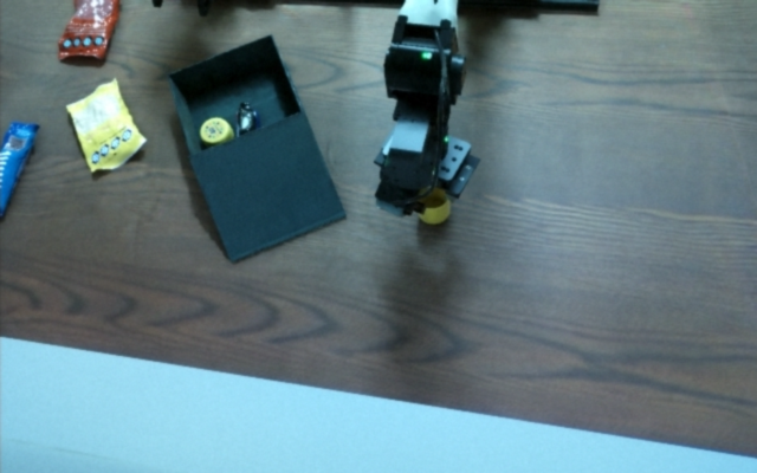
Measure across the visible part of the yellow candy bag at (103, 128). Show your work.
Physical size ≈ 9.8 cm
Opposite edges: (80, 140), (130, 115)
Size in pixels = sqrt((130 - 80)^2 + (140 - 115)^2) = 56 px
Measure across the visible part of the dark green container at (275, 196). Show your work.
Physical size ≈ 20.1 cm
Opposite edges: (194, 170), (309, 124)
Size in pixels = sqrt((309 - 194)^2 + (170 - 124)^2) = 124 px
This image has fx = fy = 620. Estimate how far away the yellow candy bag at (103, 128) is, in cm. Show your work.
Depth = focal length * physical size / size in pixels = 620 * 9.8 / 56 = 108.5 cm
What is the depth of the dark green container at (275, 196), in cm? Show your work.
Depth = focal length * physical size / size in pixels = 620 * 20.1 / 124 = 100.5 cm
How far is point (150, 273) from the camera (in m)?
1.03
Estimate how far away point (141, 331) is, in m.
0.99
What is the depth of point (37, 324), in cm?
101.6
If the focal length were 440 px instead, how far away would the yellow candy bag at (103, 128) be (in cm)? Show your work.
Depth = focal length * physical size / size in pixels = 440 * 9.8 / 56 = 77.0 cm
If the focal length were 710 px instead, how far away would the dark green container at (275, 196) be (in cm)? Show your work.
Depth = focal length * physical size / size in pixels = 710 * 20.1 / 124 = 115.1 cm
